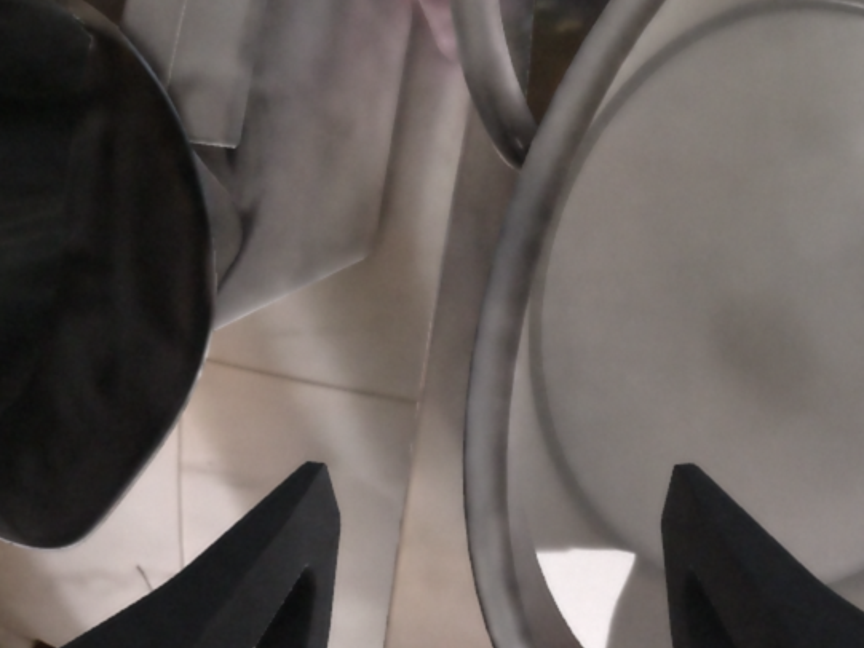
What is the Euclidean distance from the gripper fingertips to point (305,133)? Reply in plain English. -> Around 28.8 centimetres, I'd say.
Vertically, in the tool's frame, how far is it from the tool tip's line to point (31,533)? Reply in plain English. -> Jog 7.1 centimetres down.
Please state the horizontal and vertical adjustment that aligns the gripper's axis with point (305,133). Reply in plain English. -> Move 11.1 centimetres left and 2.5 centimetres down.
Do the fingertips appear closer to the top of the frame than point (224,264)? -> No.
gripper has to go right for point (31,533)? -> No
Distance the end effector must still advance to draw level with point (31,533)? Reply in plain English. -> 2.4 centimetres more.
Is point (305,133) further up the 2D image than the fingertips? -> Yes.
